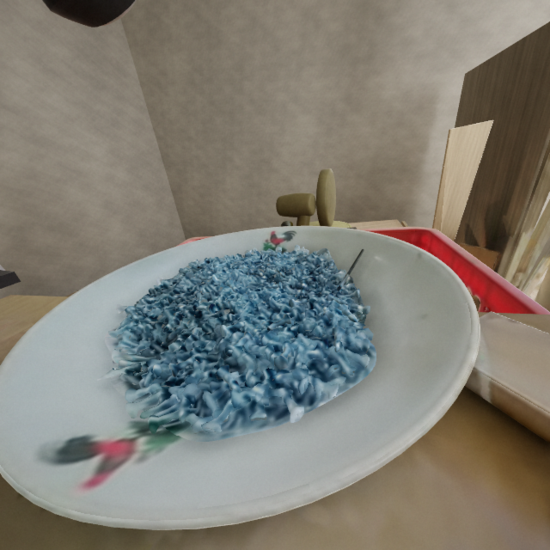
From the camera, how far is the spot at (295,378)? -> 8.1 centimetres
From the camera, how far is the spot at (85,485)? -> 5.2 centimetres
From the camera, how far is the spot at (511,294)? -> 25.9 centimetres
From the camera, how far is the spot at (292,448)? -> 5.8 centimetres
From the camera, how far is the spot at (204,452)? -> 6.2 centimetres
